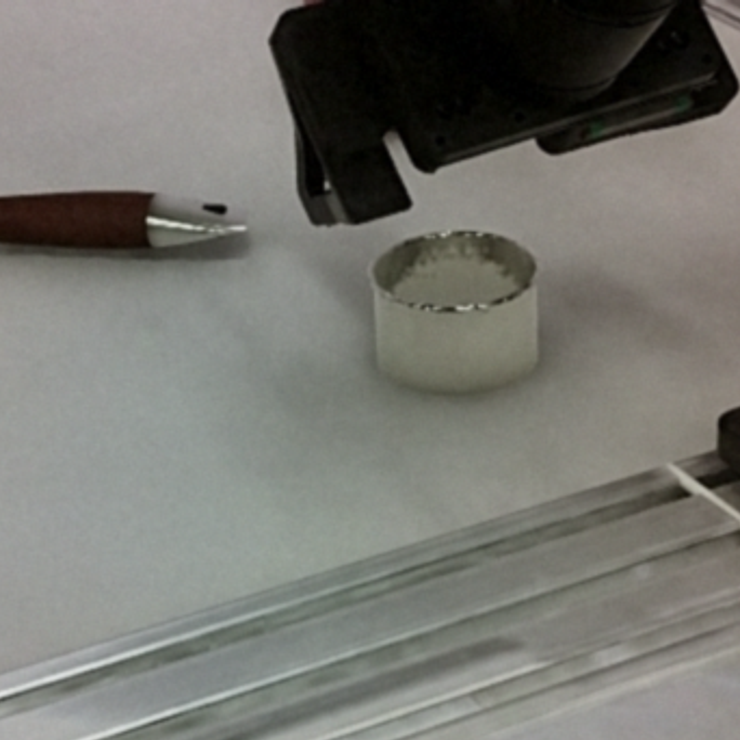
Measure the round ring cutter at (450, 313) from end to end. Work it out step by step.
Actual size ≈ 5.5 cm
Edges: (374, 313), (536, 313)
Apparent size = 536 − 374 = 162 px
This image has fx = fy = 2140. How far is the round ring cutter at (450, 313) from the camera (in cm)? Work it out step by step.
Depth = focal length × actual size ÷ apparent size = 2140 × 5.5 ÷ 162 = 72.7 cm
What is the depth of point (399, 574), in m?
0.624
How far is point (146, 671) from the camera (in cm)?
58.8
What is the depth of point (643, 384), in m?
0.730
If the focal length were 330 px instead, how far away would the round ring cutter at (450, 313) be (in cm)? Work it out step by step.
Depth = focal length × actual size ÷ apparent size = 330 × 5.5 ÷ 162 = 11.2 cm
